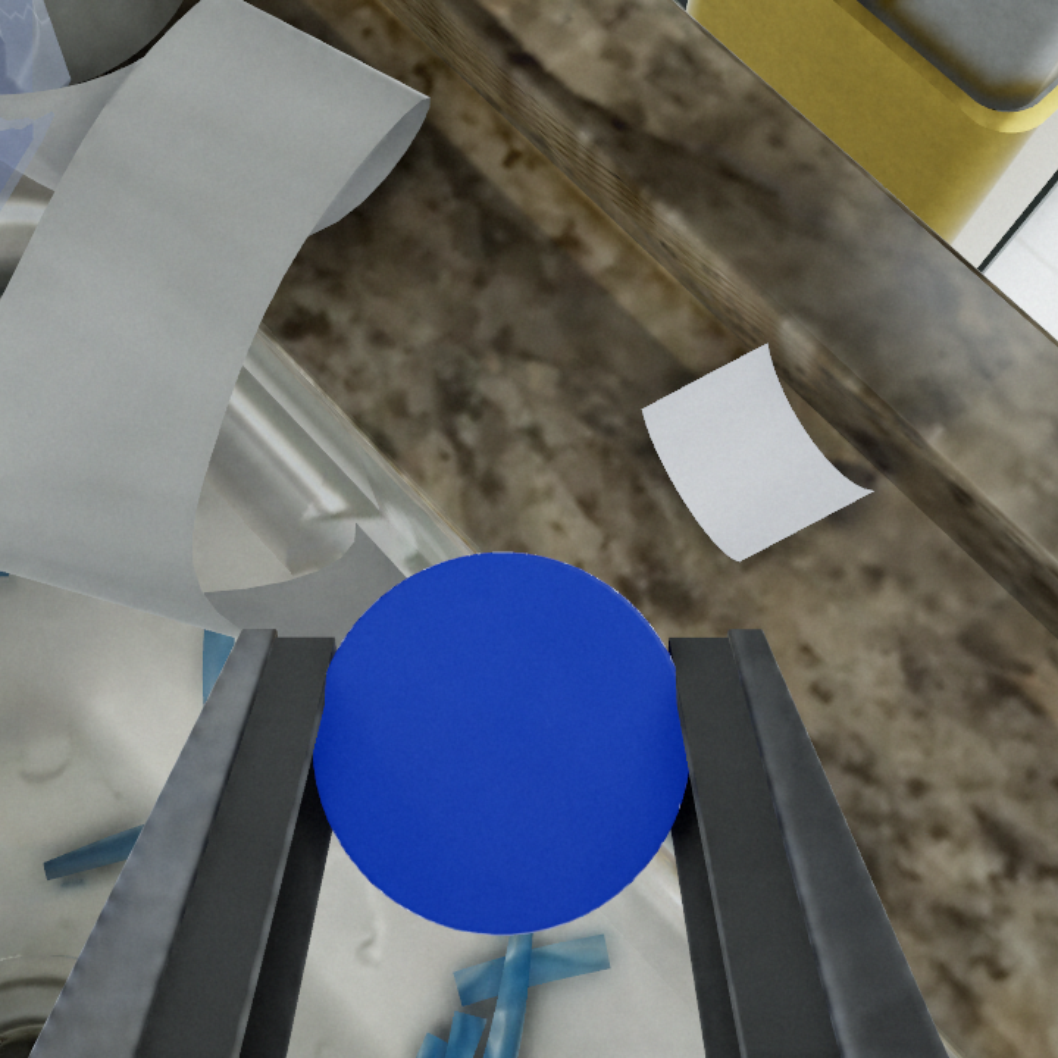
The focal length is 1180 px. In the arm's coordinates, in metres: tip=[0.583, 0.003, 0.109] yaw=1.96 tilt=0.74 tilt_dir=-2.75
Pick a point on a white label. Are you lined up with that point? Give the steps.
White label: pixel (738, 488)
Spot straight below the gripper: (508, 719)
Gap right in the image ≈ 0.049 m
Gap up in the image ≈ 0.054 m
Image right, in the arm's axes = (cos(yaw), sin(yaw)) = (cos(1.96), sin(1.96)) = (-0.379, 0.925)
Image up, in the arm's axes = (-sin(yaw), cos(yaw)) = (-0.925, -0.379)
Move = gap right * image right + gap up * image up = 0.049 * (-0.379, 0.925) + 0.054 * (-0.925, -0.379) = (-0.069, 0.025) m
Goal = tip + move = (0.583, 0.003) + (-0.069, 0.025) = (0.514, 0.028) m
Length of the move = sqrt((-0.069)^2 + 0.025^2) = 0.073 m
Lined up (within 0.02 m)? 0.073 >= 0.02, so no
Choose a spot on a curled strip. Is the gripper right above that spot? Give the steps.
Curled strip: pixel (215, 200)
Spot straight below the gripper: (508, 719)
Gap right in the image ≈ -0.060 m
Gap up in the image ≈ 0.106 m
Image right, in the arm's axes = (cos(yaw), sin(yaw)) = (cos(1.96), sin(1.96)) = (-0.379, 0.925)
Image up, in the arm's axes = (-sin(yaw), cos(yaw)) = (-0.925, -0.379)
Move = gap right * image right + gap up * image up = -0.060 * (-0.379, 0.925) + 0.106 * (-0.925, -0.379) = (-0.075, -0.096) m
Goal = tip + move = (0.583, 0.003) + (-0.075, -0.096) = (0.508, -0.093) m
Length of the move = sqrt((-0.075)^2 + (-0.096)^2) = 0.122 m
Lined up (within 0.02 m)? 0.122 >= 0.02, so no
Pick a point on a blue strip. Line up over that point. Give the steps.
Blue strip: pixel (58, 866)
Spot straight below the gripper: (508, 719)
Gap right in the image ≈ -0.153 m
Gap up in the image ≈ -0.032 m
Image right, in the arm's axes = (cos(yaw), sin(yaw)) = (cos(1.96), sin(1.96)) = (-0.379, 0.925)
Image up, in the arm's axes = (-sin(yaw), cos(yaw)) = (-0.925, -0.379)
Move = gap right * image right + gap up * image up = -0.153 * (-0.379, 0.925) + (-0.032) * (-0.925, -0.379) = (0.088, -0.129) m
Goal = tip + move = (0.583, 0.003) + (0.088, -0.129) = (0.671, -0.126) m
Length of the move = sqrt(0.088^2 + (-0.129)^2) = 0.156 m
Already lined up (within 0.02 m)? 0.156 >= 0.02, so no
